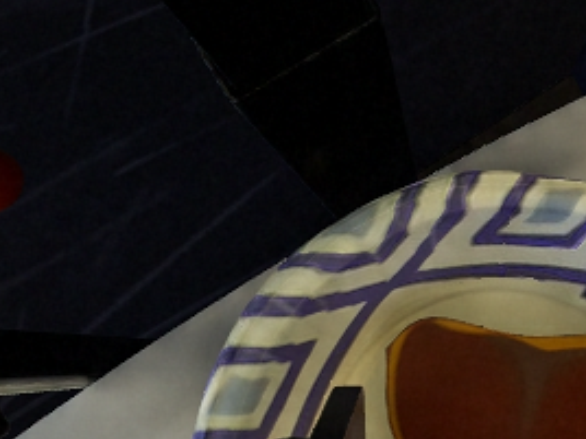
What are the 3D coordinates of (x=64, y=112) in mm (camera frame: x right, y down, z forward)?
(-312, -151, 1089)

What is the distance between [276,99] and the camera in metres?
0.346

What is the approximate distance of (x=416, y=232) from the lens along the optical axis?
17.0 centimetres

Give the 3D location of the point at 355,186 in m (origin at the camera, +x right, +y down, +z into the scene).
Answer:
(0.049, -0.025, 0.540)

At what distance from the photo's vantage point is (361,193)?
1.854ft

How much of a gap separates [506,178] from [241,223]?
847 millimetres

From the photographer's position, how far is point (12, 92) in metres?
1.110

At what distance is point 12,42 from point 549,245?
108.8 centimetres

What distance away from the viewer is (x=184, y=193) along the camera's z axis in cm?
103.0

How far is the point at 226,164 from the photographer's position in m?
1.025

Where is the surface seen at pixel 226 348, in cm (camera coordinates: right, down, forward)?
(-1.5, 3.0, 17.1)

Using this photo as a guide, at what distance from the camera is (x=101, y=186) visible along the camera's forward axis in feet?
3.467

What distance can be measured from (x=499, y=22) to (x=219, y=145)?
17.14 inches

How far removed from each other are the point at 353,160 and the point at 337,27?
6.57 inches

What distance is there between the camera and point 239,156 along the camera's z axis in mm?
1024

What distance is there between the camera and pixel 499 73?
96.6 centimetres

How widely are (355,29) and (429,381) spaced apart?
7.70 inches
